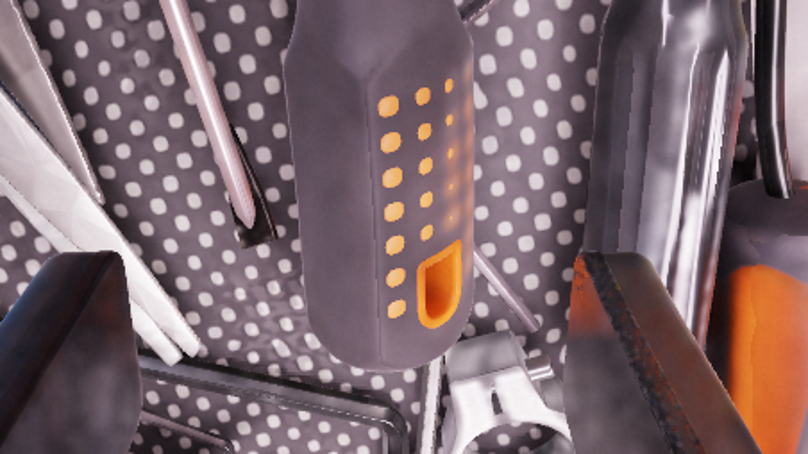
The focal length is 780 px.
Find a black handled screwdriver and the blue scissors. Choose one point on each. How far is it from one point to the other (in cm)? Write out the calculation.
Black handled screwdriver: at (678, 154), depth ≈ 12.6 cm
Blue scissors: at (16, 163), depth ≈ 13.9 cm
Offset in the image plane ≈ 11.3 cm
Depth offset = 13.9 − 12.6 = 1.3 cm
Total distance = √(offset in the image plane² + depth offset²) = √(11.3² + 1.3²) = 11.4 cm
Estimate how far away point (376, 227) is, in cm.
12.3
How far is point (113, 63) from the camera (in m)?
0.145
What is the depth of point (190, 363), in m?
0.167
